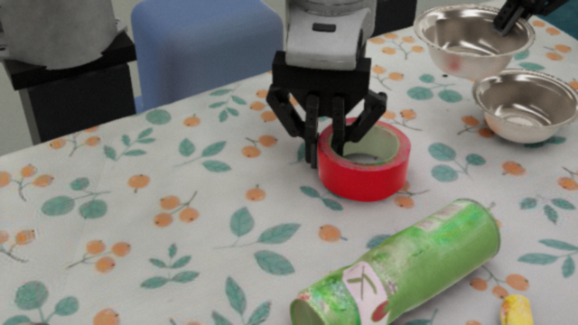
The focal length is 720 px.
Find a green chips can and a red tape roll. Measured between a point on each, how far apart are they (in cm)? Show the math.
Green chips can: at (368, 291), depth ≈ 61.3 cm
Red tape roll: at (341, 183), depth ≈ 78.1 cm
Difference in the image plane ≈ 8.7 cm
Depth difference = 78.1 - 61.3 = 16.8 cm
Total distance = √(difference in the image plane² + depth difference²) = √(8.7² + 16.8²) = 18.9 cm
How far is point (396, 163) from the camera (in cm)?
77.0
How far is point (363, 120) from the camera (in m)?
0.768
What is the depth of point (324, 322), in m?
0.587
